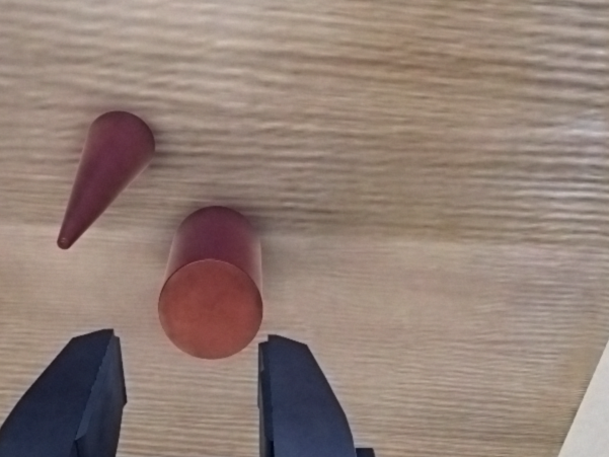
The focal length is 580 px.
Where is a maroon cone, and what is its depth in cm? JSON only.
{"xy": [123, 137], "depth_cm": 19.3}
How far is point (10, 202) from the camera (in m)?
0.22
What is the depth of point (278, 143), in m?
0.21
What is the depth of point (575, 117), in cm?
20.8
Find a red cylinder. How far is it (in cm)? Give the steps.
Pixel: (203, 297)
Edge pixels: (210, 205), (210, 359)
Apparent span = 359 - 205 = 154 px
Physical span ~ 5.6 cm
Distance from the camera = focal length * physical span / apparent span = 580 * 5.6 / 154 = 21.1 cm
